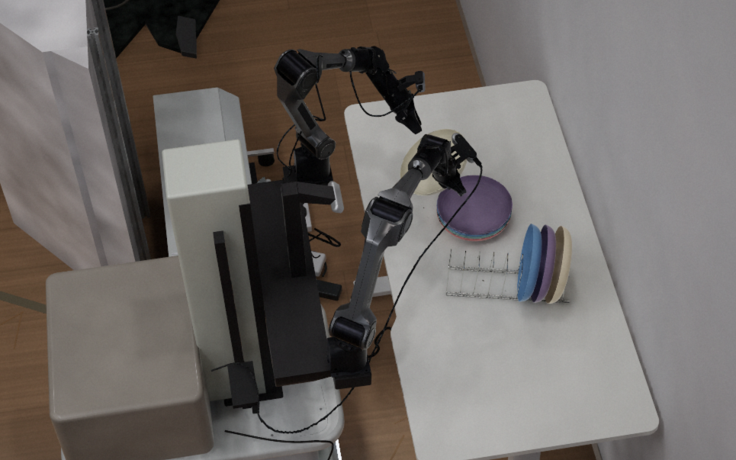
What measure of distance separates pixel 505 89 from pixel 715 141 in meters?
1.418

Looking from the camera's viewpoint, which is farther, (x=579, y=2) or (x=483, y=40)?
(x=483, y=40)

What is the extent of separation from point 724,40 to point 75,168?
2.138 metres

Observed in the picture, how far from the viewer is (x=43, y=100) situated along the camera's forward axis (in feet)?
13.306

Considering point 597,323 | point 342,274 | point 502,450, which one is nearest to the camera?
point 502,450

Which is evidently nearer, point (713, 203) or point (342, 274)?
point (713, 203)

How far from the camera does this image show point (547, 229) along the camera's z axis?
11.913 feet

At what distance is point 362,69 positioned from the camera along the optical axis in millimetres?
3655

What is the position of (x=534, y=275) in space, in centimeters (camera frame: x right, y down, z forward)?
(41.0, 11.1, 358.9)

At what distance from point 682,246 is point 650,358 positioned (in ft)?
1.567

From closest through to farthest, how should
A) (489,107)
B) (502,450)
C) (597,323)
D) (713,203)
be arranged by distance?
(713,203) → (502,450) → (597,323) → (489,107)

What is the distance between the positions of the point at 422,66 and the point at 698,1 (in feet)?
8.391

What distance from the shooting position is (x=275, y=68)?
11.558 feet

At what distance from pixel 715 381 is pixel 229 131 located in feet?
6.815

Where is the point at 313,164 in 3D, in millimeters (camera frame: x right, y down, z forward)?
(-141, -170, 3773)

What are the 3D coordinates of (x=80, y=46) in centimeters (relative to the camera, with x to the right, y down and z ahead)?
(-76.4, -48.8, 386.2)

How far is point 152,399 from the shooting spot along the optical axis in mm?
3613

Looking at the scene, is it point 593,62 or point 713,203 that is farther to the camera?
point 593,62

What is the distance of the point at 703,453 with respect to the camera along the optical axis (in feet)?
10.565

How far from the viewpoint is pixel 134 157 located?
4.678m

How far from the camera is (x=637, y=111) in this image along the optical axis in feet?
10.985

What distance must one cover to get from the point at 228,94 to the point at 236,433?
4.481ft

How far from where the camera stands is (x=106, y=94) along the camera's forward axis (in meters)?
4.075
